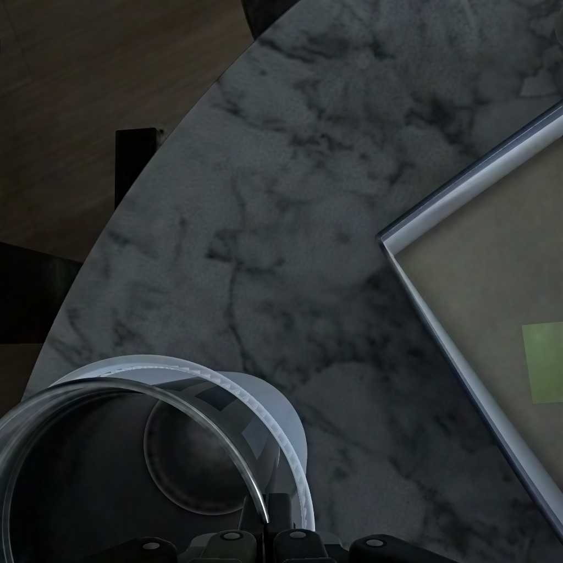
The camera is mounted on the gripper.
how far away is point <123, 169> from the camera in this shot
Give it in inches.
approximately 40.1 inches
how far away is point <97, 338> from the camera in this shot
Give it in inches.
approximately 14.1 inches
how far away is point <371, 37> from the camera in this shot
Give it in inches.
approximately 13.7 inches
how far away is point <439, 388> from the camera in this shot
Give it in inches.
approximately 12.9 inches
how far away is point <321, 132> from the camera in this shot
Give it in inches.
approximately 13.7 inches
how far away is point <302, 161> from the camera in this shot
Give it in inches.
approximately 13.7 inches
